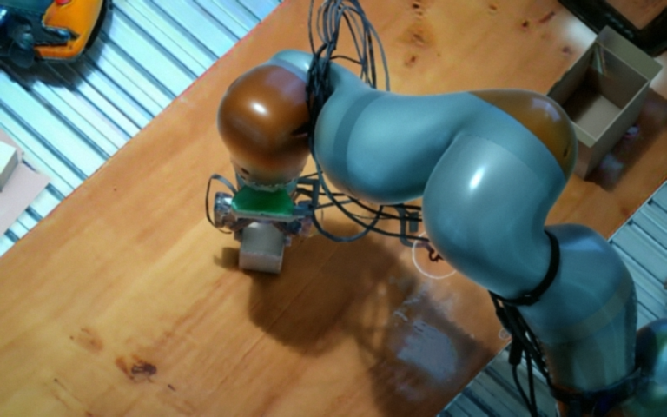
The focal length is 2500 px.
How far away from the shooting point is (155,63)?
3657mm

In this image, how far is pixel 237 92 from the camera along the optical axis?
10.148 ft

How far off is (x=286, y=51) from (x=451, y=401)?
1.933 feet

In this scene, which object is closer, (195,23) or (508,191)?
(508,191)

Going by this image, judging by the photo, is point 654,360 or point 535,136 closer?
point 535,136

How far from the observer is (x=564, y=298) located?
2907 millimetres

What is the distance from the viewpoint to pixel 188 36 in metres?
3.690

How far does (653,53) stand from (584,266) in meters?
0.855

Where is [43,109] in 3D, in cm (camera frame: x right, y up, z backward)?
(-41.8, 14.2, -361.6)

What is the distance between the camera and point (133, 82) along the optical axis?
3.643 meters

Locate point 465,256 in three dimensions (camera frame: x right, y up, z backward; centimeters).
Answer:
(14.9, -5.4, -282.9)

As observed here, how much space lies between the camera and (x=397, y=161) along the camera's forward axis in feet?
9.657

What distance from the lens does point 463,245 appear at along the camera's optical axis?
2.817 meters

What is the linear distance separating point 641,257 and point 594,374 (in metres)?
0.618

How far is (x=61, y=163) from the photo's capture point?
11.748ft

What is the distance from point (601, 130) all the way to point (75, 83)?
0.767 meters

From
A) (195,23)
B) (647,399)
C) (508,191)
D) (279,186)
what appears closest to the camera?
(508,191)
